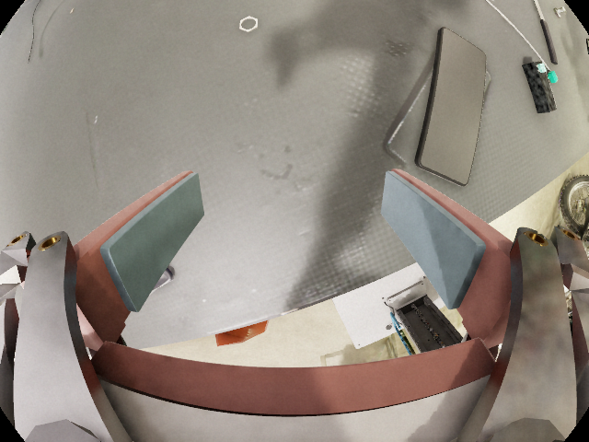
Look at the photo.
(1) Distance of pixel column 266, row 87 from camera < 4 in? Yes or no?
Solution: No
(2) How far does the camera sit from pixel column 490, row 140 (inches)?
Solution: Roughly 8 in from the viewpoint.
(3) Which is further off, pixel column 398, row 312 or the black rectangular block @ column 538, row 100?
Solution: My answer is pixel column 398, row 312.
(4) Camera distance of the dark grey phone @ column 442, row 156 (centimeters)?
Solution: The depth is 21 cm.
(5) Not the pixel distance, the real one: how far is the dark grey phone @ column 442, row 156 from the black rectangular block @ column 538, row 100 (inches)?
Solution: About 9 in.
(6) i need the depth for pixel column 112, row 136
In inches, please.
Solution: Estimated at 8 in.
